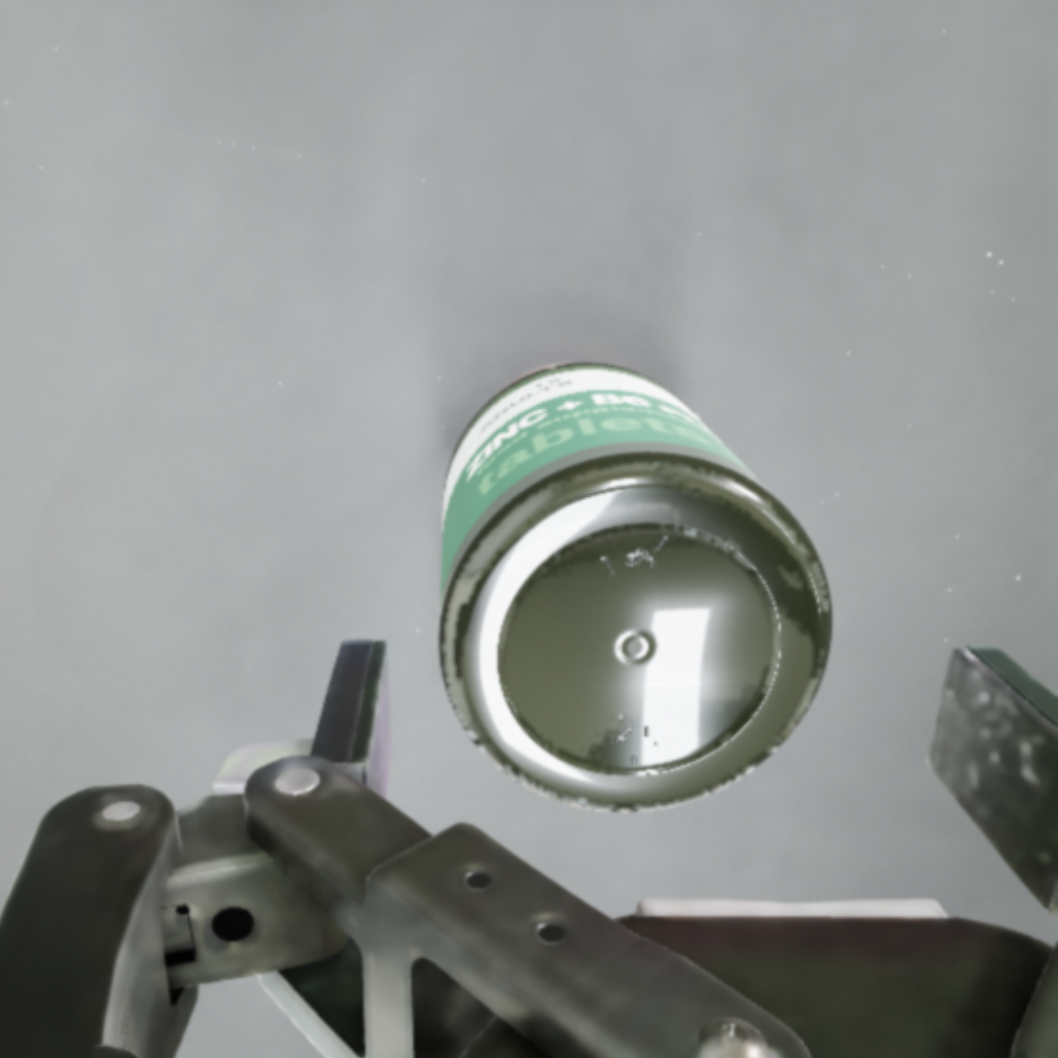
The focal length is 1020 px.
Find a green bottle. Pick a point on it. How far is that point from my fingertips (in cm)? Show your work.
Where the fingertips would meet: at (645, 659), depth ~ 17.1 cm
Green bottle: at (595, 582), depth ~ 16.0 cm
Forward = object depth - fingertip depth = 16.0 - 17.1 = -1.1 cm
Right of the fingertips ~ -1.0 cm
Down from the fingertips ~ -1.3 cm
Distance = sqrt(forward**2 + right**2 + down**2) = sqrt((-1.1)**2 + (-1.0)**2 + (-1.3)**2) = 2.0 cm
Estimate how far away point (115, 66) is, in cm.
23.3
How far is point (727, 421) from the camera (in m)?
0.264
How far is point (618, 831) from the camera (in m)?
0.315
